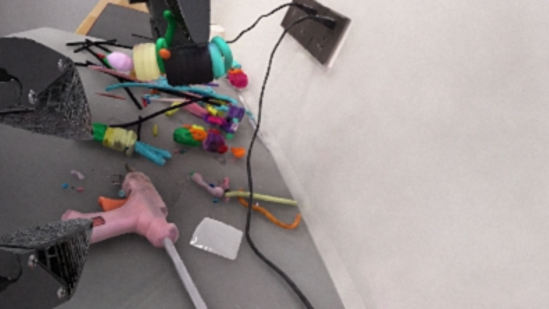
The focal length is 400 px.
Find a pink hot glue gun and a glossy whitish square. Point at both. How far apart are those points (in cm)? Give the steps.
Pink hot glue gun: pixel (150, 216), depth ~ 37.4 cm
Glossy whitish square: pixel (228, 243), depth ~ 41.7 cm
Difference across the image ~ 7.9 cm
Depth difference = 41.7 - 37.4 = 4.3 cm
Straight-line distance = sqrt(difference across the image**2 + depth difference**2) = sqrt(7.9**2 + 4.3**2) = 9.0 cm
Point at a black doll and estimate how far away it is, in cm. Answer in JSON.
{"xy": [183, 72], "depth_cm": 24.8}
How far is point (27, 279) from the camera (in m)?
0.116
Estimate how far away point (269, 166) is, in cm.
64.7
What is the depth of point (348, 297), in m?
0.450
